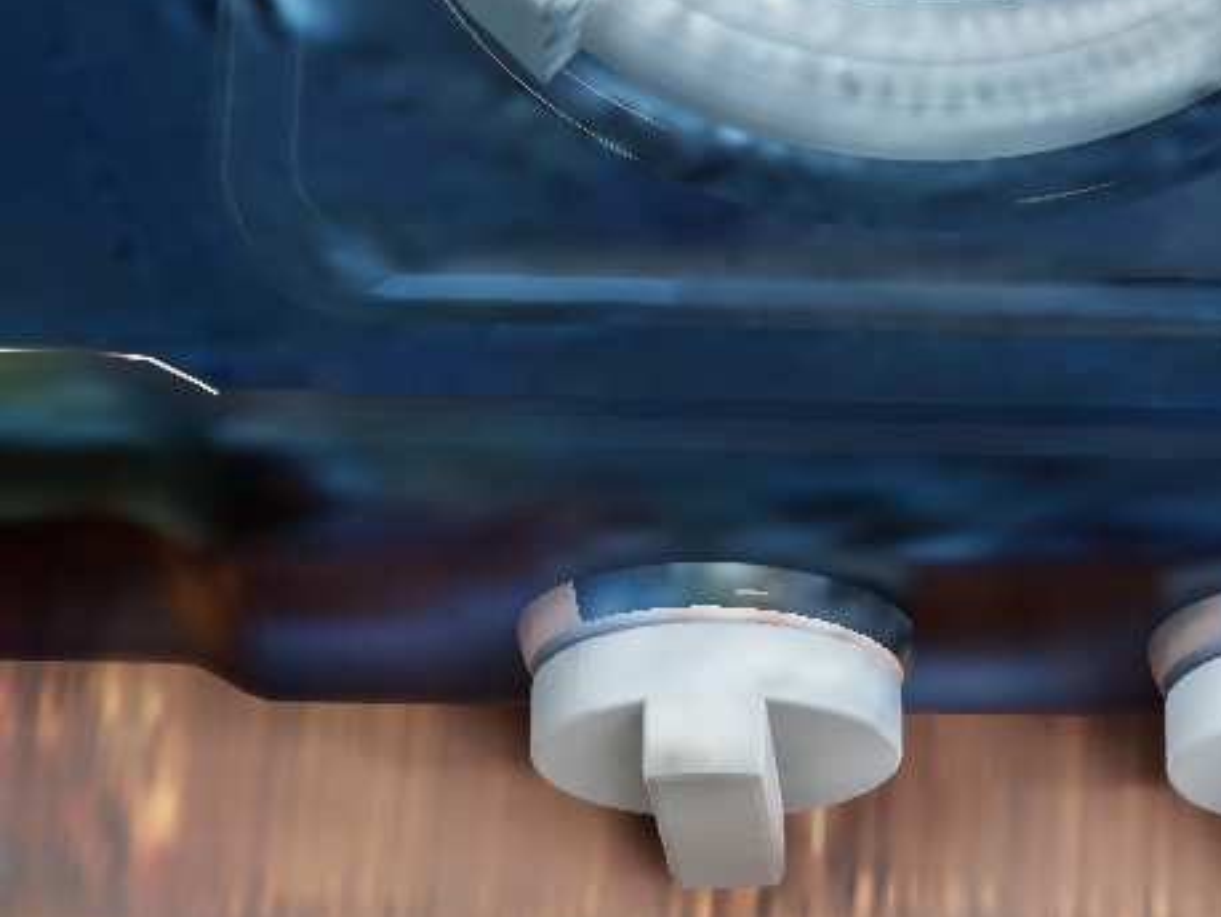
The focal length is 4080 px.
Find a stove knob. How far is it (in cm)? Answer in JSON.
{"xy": [718, 769], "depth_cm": 29.1}
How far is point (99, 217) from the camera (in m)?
0.29
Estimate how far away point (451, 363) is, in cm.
28.8
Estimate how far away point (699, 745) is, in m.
0.29
